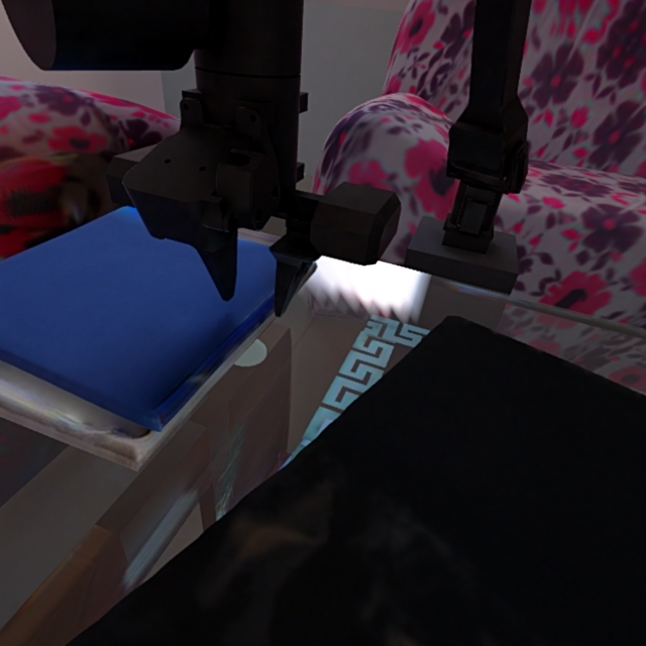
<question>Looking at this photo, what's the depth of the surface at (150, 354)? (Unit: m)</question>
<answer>About 0.273 meters.</answer>
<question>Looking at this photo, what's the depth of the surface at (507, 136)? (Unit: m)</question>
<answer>About 0.439 meters.</answer>
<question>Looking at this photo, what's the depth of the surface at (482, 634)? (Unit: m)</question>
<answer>About 0.180 meters.</answer>
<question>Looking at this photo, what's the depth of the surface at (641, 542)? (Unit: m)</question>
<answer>About 0.222 meters.</answer>
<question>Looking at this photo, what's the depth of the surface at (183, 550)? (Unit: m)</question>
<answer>About 0.196 meters.</answer>
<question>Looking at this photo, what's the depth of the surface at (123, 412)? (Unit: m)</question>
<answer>About 0.237 meters.</answer>
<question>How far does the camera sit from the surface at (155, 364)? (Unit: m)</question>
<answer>It's about 0.265 meters away.</answer>
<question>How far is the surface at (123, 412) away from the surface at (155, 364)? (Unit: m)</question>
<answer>The distance is about 0.038 meters.</answer>
